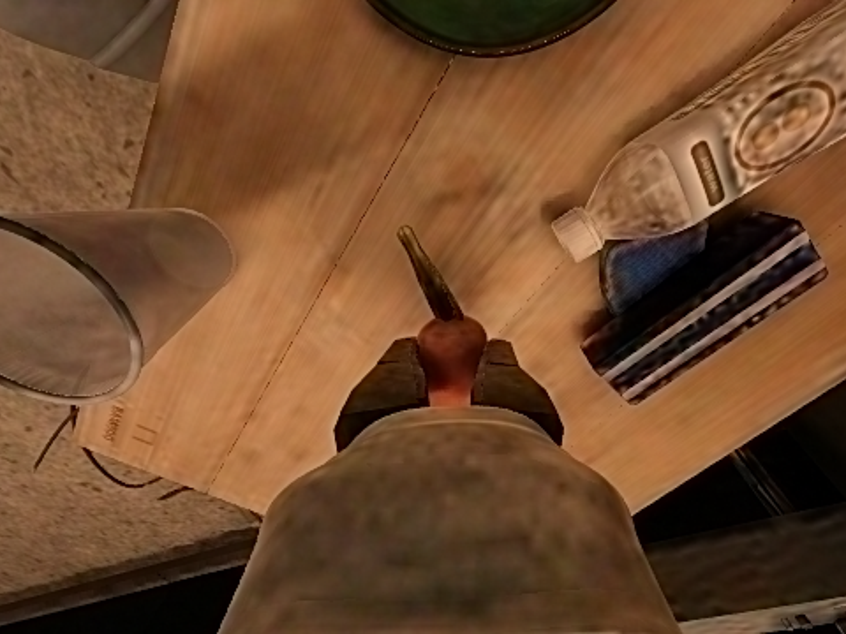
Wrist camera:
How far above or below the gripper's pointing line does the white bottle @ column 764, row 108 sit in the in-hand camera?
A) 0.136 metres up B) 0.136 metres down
A)
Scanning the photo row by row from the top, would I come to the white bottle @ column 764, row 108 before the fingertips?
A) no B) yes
B)
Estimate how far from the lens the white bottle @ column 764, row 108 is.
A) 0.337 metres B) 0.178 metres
B)
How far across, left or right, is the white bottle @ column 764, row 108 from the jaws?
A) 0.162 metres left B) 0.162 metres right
B)
